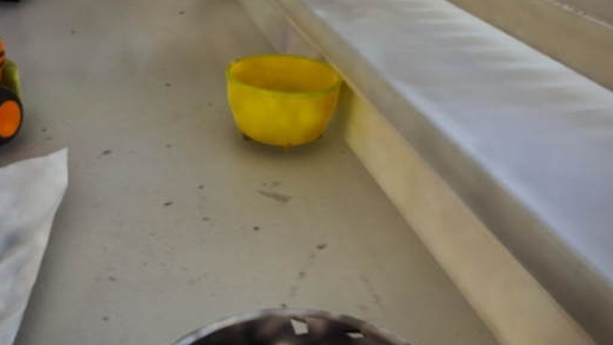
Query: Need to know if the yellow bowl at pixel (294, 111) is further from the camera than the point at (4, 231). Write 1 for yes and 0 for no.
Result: 1
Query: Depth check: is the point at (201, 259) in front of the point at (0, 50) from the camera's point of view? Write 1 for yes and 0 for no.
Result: 1
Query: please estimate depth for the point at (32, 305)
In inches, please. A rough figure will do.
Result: About 9 in
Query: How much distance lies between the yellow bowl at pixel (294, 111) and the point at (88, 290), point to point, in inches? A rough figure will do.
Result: About 5 in
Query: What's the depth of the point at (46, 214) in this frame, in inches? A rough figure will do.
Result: About 9 in
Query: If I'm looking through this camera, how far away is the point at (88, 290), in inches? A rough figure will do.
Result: About 9 in
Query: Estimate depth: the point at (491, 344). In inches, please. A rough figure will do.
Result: About 8 in
